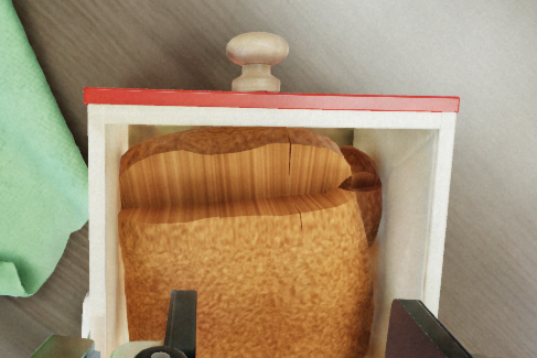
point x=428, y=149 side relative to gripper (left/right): Right
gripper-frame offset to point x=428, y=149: Right: 4.7 centimeters, up: 4.7 centimeters and forward: 2.6 centimeters
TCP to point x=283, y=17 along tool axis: 10.8 centimeters
